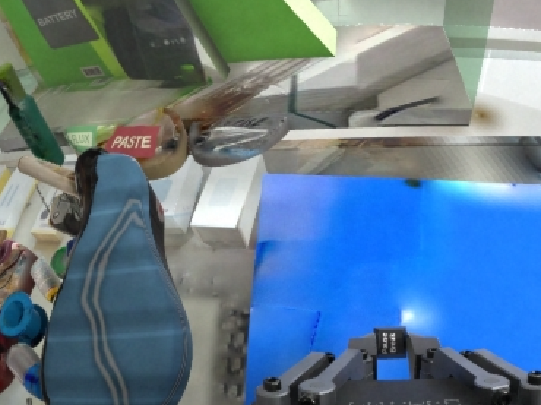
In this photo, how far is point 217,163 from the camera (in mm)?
395

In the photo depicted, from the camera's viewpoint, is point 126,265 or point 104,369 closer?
point 104,369

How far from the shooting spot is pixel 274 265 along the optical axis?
0.314m

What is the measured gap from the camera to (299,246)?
32.1 cm

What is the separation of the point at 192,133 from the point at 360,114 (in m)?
0.165

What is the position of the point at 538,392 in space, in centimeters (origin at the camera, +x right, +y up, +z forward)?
(7.1, -5.5, 9.1)

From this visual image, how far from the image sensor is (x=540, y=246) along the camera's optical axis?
10.84 inches

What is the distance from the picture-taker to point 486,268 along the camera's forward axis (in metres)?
0.276

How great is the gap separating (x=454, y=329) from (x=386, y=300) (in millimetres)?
51

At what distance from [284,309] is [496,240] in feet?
0.556

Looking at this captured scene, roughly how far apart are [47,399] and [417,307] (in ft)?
0.860

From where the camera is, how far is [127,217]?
0.289 m

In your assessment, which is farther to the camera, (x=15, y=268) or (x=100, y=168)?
(x=15, y=268)

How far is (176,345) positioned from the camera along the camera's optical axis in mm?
254

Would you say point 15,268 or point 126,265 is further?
point 15,268

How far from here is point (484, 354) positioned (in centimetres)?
12.5

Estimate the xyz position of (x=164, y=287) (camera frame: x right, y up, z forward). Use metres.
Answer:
(-0.071, -0.055, 0.269)
